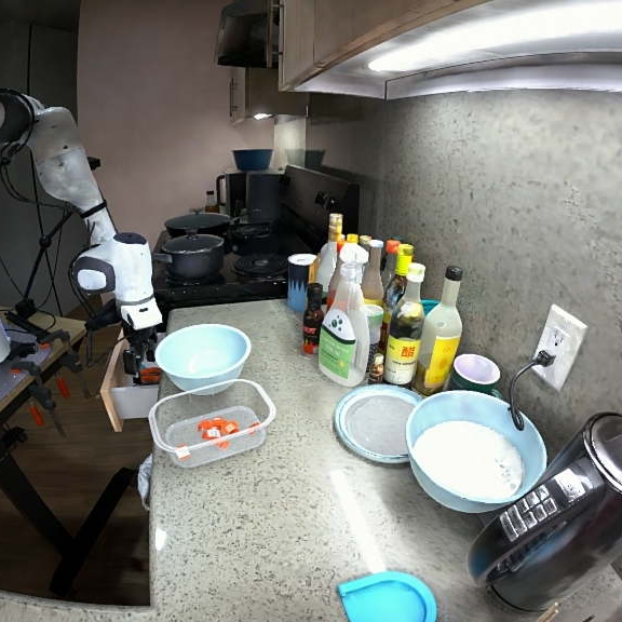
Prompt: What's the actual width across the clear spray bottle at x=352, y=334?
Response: I'd say 0.096 m.

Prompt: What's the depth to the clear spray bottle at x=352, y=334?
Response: I'd estimate 0.627 m.

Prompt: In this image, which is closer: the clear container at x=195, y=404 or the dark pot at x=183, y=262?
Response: The clear container is the nearer one.

